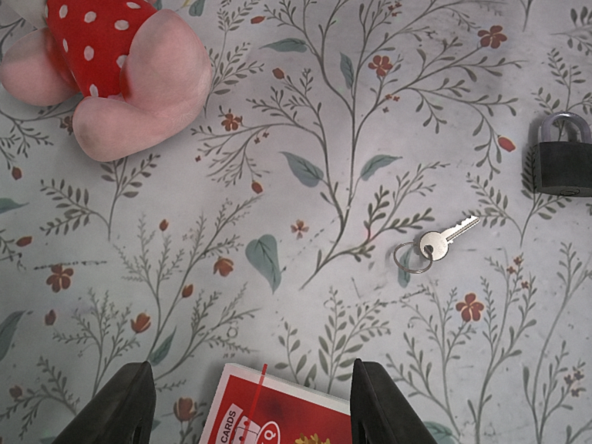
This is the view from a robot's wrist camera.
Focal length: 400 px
Am I right that the pink plush toy at x=119, y=113 is closer to the camera than the spot at pixel x=161, y=201, or not?

yes

Am I right that the spot at pixel x=411, y=295 is closer to the camera than the spot at pixel x=555, y=39, or not?

yes

For this image, is the black padlock at x=556, y=169 less than 50 centimetres away from the camera?

yes

Quick one: depth of the silver key at x=442, y=242?

22.4 centimetres

Please tell me the depth of the spot at pixel x=575, y=132 as seen from the camera.

24.1 centimetres

Would you say the spot at pixel x=475, y=187 sits under 50 centimetres away from the camera?

yes

